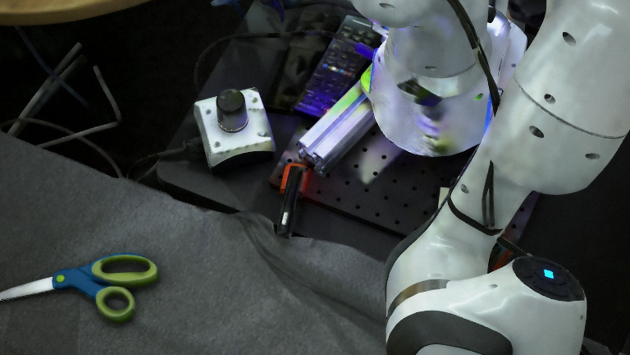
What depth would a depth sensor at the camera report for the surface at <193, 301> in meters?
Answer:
The surface at <193, 301> is at a depth of 2.08 m.
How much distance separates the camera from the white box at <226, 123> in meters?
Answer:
The z-distance from the camera to the white box at <226, 123> is 2.13 m.
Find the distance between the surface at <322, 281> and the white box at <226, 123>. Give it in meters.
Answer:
Going straight from the surface at <322, 281> to the white box at <226, 123> covers 0.22 m.
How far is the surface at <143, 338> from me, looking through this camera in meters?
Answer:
The photo places the surface at <143, 338> at a depth of 2.06 m.
